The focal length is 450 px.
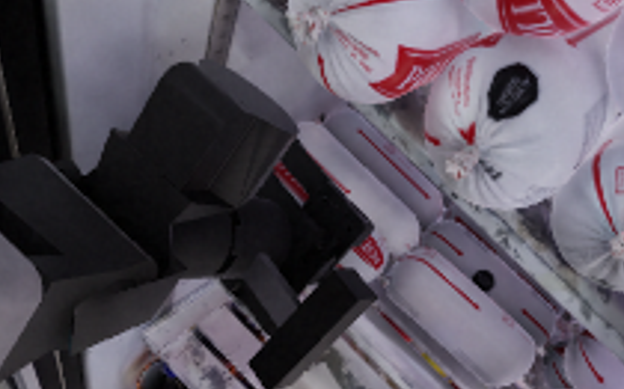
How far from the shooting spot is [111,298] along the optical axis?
187 mm

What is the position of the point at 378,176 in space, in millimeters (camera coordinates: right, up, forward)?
(84, 11, 506)

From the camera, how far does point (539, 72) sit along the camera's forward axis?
0.160 m

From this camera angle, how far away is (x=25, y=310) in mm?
152

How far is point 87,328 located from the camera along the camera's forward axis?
18.5 cm

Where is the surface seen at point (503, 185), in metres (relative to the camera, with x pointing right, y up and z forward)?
(0.079, 0.001, 0.172)

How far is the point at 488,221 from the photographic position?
8.16 inches

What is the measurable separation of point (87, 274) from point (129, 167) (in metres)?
0.065

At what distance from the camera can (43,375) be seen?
554mm

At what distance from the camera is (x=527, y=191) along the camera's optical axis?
172mm

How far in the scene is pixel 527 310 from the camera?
0.433 meters

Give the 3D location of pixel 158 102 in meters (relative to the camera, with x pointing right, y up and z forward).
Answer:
(-0.061, 0.034, 0.213)

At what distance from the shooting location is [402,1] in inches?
6.74
